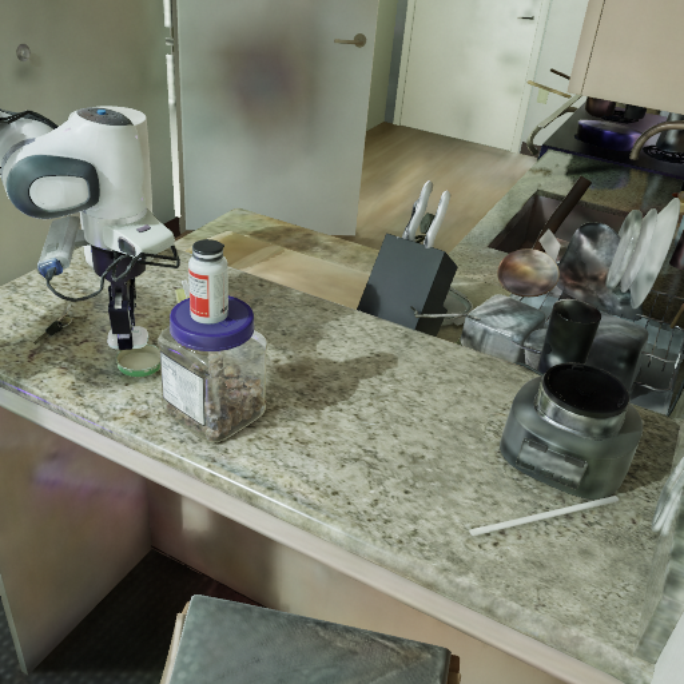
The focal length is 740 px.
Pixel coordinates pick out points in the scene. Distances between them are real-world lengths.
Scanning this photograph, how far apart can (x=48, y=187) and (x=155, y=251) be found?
15.7 cm

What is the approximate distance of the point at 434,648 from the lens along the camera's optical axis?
1.19 m

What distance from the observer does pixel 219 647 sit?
1145 mm

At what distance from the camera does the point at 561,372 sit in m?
1.07

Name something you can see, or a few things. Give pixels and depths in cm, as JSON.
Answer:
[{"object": "white bottle", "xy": [214, 307], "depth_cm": 97.4}, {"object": "clear container", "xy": [195, 381], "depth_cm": 99.4}, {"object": "thin white stick", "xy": [595, 502], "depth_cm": 100.2}]

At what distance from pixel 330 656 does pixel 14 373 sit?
65.9 centimetres

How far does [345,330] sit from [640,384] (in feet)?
1.93

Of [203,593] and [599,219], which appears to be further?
[599,219]

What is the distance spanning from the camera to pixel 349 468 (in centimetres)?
102.7

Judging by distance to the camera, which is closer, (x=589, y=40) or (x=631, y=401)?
(x=589, y=40)

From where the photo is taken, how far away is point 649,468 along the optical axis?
107.9cm

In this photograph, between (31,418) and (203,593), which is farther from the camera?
(203,593)

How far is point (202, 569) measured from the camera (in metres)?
2.01

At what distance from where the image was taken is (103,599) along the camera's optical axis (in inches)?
76.19

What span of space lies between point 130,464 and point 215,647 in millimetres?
317

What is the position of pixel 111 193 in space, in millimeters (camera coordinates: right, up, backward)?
(-305, 197, -974)

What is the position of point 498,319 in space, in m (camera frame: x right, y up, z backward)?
(0.307, 0.043, -1.437)

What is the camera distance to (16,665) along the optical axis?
1.76 meters
